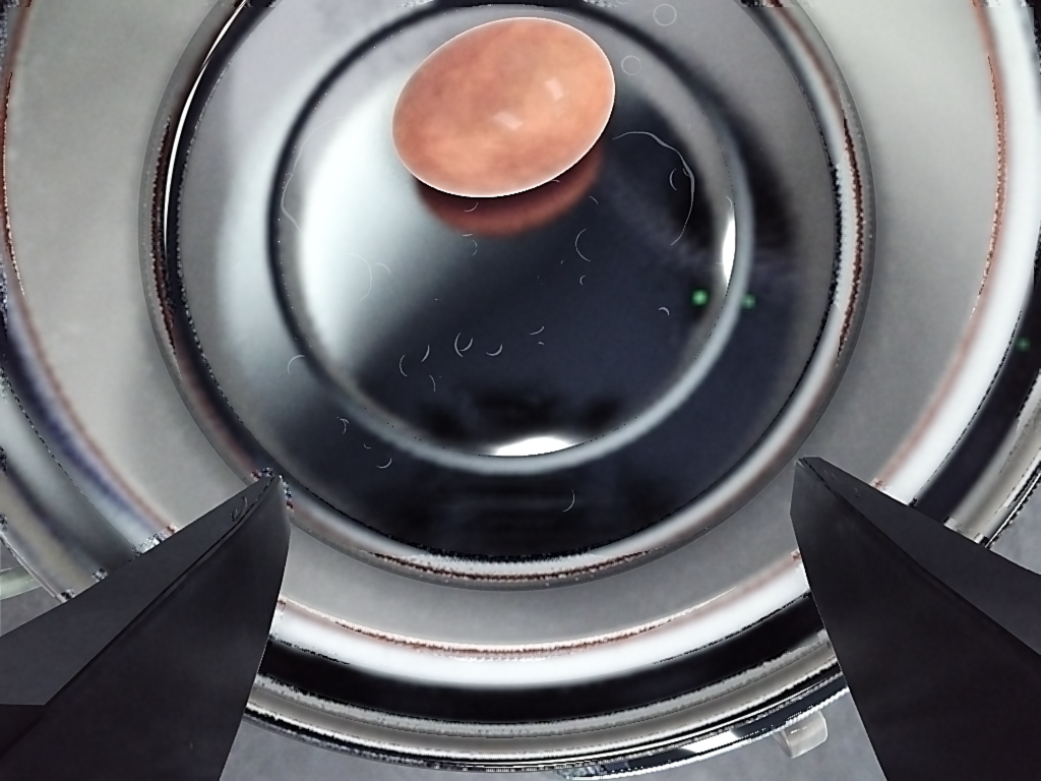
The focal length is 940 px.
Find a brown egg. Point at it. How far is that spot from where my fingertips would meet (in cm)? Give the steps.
Where the fingertips would meet: at (539, 504), depth ~ 13.6 cm
Brown egg: at (533, 119), depth ~ 22.3 cm
Forward = object depth - fingertip depth = 22.3 - 13.6 = 8.7 cm
Right of the fingertips ~ 0.0 cm
Down from the fingertips ~ -8.0 cm
Total distance = sqrt(forward**2 + right**2 + down**2) = sqrt(8.7**2 + 0.0**2 + (-8.0)**2) = 11.8 cm
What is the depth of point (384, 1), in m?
0.265
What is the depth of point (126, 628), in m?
0.092
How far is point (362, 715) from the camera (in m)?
0.174
